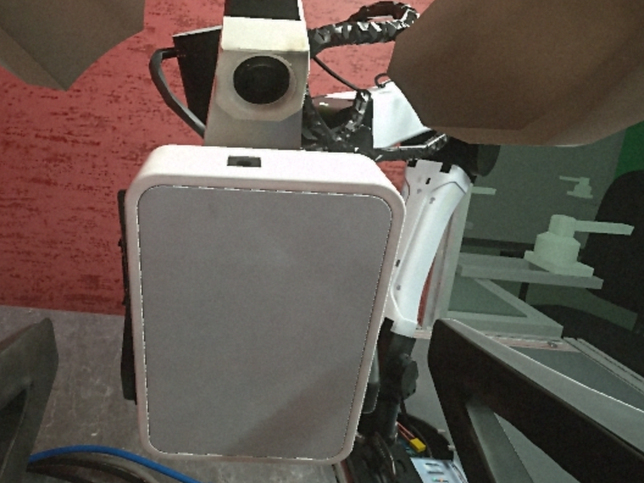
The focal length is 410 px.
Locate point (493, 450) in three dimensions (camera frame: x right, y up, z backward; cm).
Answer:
(3.2, -4.0, -9.8)

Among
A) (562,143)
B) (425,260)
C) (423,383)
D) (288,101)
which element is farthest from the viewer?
(423,383)

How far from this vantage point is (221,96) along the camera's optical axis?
5.48 inches

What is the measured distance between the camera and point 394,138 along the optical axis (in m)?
0.382

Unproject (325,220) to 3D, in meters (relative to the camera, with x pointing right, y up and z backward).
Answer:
(-0.001, 0.006, -0.103)

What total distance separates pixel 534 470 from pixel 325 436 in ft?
1.743

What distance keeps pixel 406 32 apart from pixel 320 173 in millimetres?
86

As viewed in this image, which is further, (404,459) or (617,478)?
(404,459)

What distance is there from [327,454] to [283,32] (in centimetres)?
14.1

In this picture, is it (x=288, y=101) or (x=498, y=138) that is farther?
(x=288, y=101)

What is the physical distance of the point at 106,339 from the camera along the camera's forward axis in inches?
24.58

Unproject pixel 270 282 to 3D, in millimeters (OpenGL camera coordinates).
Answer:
(-15, -10, -110)

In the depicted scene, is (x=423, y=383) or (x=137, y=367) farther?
(x=423, y=383)

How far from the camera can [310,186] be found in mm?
98

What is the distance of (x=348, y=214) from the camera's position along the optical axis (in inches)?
4.07

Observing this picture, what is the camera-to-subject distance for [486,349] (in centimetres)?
9.3

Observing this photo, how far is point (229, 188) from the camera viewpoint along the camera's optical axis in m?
0.095

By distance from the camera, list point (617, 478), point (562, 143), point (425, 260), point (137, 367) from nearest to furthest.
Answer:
point (562, 143) → point (617, 478) → point (137, 367) → point (425, 260)

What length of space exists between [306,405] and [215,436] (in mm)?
31

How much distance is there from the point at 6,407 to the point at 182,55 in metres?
0.199

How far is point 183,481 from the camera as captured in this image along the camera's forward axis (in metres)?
0.413

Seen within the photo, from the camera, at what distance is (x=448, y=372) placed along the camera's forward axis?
0.345 feet
